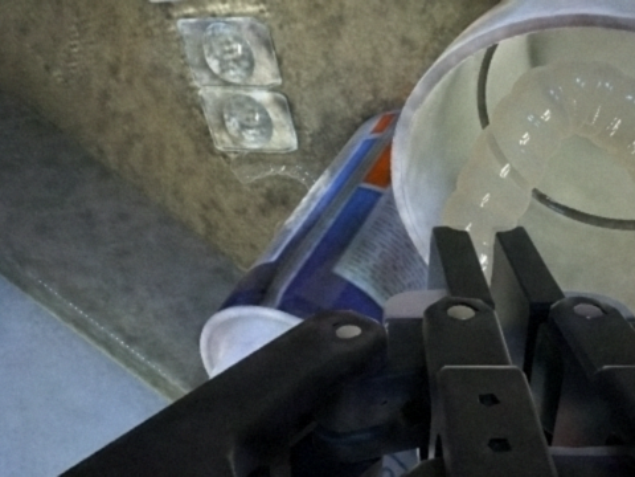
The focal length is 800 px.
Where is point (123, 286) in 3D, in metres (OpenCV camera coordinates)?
(-0.094, 0.023, 0.387)

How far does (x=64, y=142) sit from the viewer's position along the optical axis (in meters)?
0.418

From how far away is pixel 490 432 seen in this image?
93 millimetres

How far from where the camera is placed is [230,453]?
0.097 metres

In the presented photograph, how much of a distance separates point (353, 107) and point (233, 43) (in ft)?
0.185

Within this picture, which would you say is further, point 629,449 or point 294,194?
point 294,194

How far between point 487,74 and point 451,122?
2.4 cm

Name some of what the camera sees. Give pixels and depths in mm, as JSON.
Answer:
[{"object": "dental retainer", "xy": [499, 183], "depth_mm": 163}]

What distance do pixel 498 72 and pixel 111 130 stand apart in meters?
0.228

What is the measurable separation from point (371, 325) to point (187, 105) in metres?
0.262

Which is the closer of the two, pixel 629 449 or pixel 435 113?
pixel 629 449

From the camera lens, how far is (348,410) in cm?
12.3

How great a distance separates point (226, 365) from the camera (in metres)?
0.235

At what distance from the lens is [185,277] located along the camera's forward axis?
405 millimetres

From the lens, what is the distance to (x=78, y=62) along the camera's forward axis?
1.250 ft

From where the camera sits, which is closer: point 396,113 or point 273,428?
point 273,428

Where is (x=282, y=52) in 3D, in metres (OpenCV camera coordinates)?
(-0.014, -0.076, 0.324)

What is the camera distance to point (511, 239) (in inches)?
6.36
